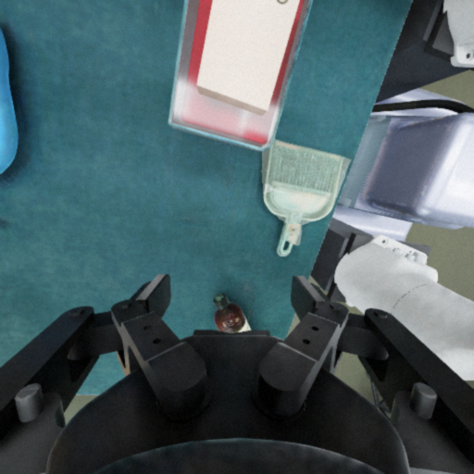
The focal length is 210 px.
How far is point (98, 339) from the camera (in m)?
0.091
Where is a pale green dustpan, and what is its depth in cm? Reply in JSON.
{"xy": [296, 180], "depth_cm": 37.2}
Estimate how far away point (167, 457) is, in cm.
2.3
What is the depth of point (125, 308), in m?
0.095
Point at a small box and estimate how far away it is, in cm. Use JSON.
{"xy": [251, 51], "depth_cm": 13.8}
